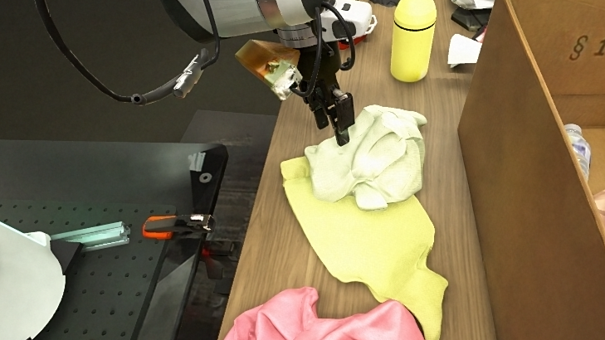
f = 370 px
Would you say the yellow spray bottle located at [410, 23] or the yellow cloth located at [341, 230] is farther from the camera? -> The yellow spray bottle
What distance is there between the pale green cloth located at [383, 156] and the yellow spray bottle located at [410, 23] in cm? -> 26.6cm
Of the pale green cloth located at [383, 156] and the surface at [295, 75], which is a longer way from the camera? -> The pale green cloth located at [383, 156]
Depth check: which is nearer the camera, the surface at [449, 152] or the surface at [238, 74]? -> The surface at [449, 152]
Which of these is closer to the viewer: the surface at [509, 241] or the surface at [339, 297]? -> The surface at [509, 241]
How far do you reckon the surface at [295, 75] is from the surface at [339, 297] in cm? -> 30.4cm
